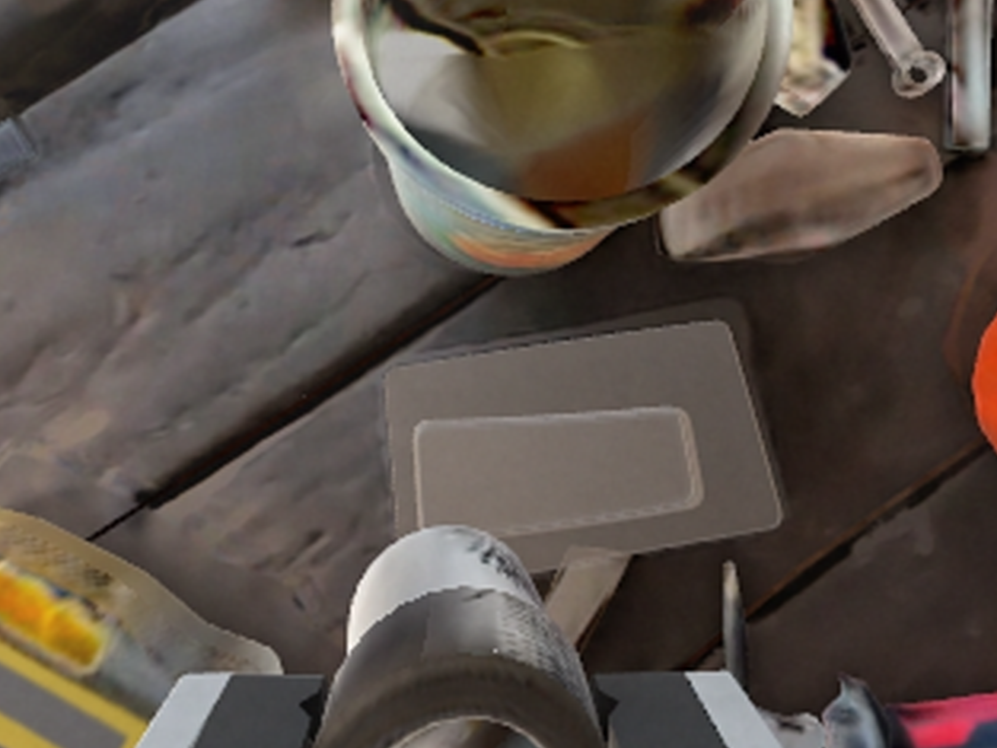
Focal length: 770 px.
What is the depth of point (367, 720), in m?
0.068
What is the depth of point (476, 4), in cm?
27.7
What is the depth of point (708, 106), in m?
0.214
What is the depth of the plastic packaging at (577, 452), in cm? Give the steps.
True size ~ 14.2 cm
Edge pixels: (392, 481), (757, 424)
Size in pixels = sqrt((757 - 392)**2 + (481 - 424)**2) = 369 px
Distance = focal length * true size / size in pixels = 770 * 14.2 / 369 = 29.6 cm
